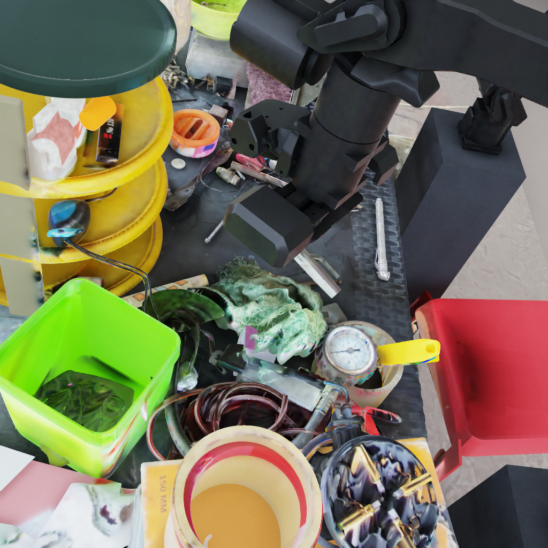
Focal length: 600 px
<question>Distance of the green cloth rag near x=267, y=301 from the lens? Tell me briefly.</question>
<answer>631 millimeters, roughly.</answer>
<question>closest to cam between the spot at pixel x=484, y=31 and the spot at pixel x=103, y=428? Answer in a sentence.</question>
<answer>That would be the spot at pixel x=484, y=31.</answer>
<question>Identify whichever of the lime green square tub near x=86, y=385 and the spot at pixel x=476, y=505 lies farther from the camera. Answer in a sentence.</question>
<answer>I think the spot at pixel x=476, y=505.</answer>
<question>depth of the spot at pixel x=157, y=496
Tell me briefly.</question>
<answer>Estimated at 433 millimeters.</answer>
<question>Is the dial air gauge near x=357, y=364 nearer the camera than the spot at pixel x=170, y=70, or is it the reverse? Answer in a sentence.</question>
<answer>The dial air gauge near x=357, y=364 is closest.</answer>
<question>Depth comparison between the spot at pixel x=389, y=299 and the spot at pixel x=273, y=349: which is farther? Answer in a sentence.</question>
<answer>The spot at pixel x=389, y=299 is the farther one.</answer>
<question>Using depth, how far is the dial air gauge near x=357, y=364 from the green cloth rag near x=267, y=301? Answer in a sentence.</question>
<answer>It comes to 115 millimeters.</answer>
